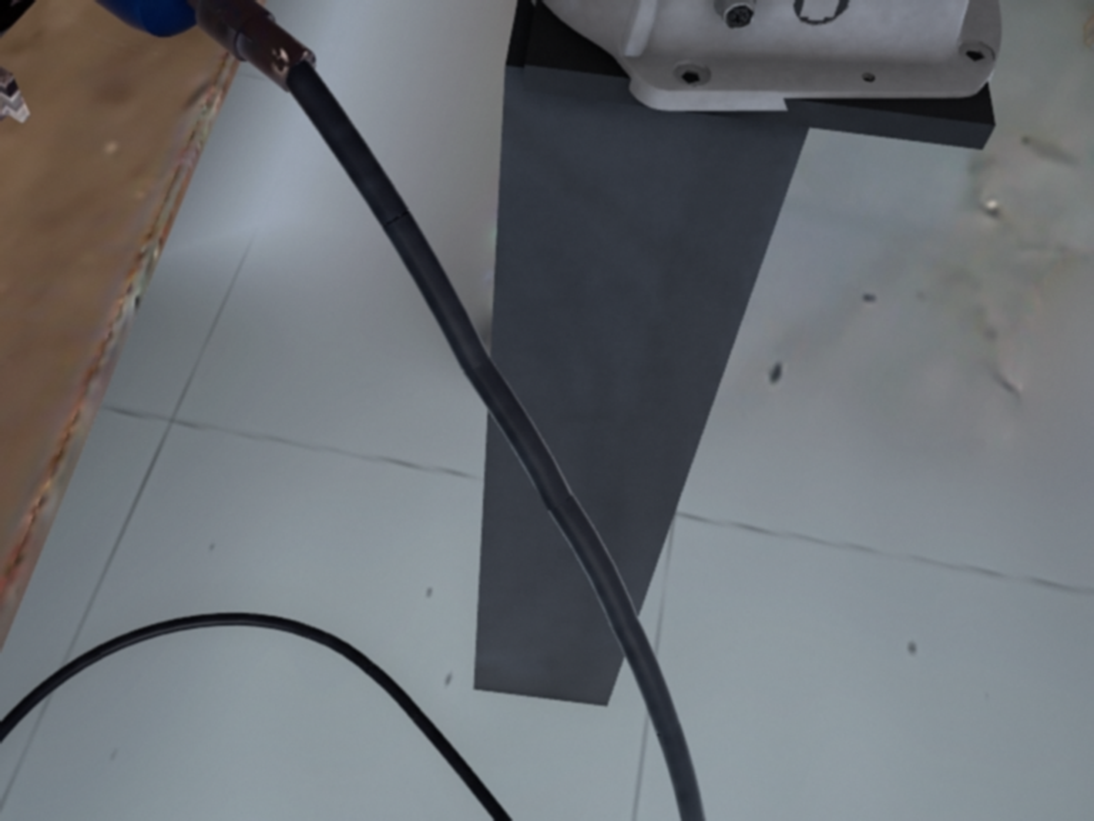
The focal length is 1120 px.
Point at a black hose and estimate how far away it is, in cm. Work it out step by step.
Location: (620, 620)
Edges: (308, 61), (699, 788)
Apparent size = √((699 - 308)² + (788 - 61)²) = 825 px
True size ≈ 40.2 cm
Distance = focal length · true size / apparent size = 1120 · 40.2 / 825 = 54.6 cm
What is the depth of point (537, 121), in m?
0.523
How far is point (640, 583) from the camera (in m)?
0.916
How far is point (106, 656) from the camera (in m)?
1.149
